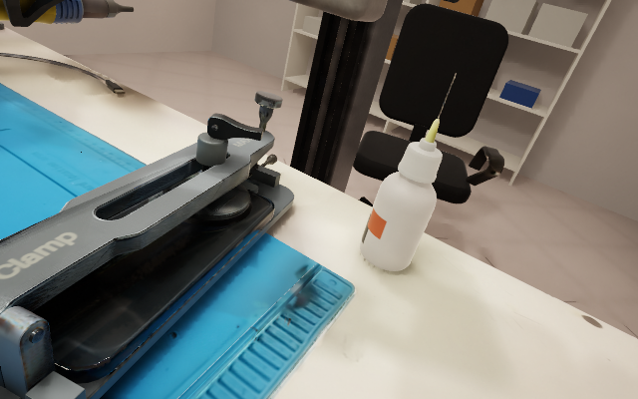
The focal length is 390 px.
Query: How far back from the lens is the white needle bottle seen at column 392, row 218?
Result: 23.4cm.
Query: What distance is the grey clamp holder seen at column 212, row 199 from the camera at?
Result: 20.8cm.
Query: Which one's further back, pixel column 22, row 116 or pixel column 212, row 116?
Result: Pixel column 22, row 116.
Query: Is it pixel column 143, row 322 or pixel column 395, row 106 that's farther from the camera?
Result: Pixel column 395, row 106.
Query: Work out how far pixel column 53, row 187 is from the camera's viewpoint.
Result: 24.5cm.
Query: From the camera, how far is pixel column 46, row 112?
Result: 32.9cm.
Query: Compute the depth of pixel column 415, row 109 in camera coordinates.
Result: 170.8cm.
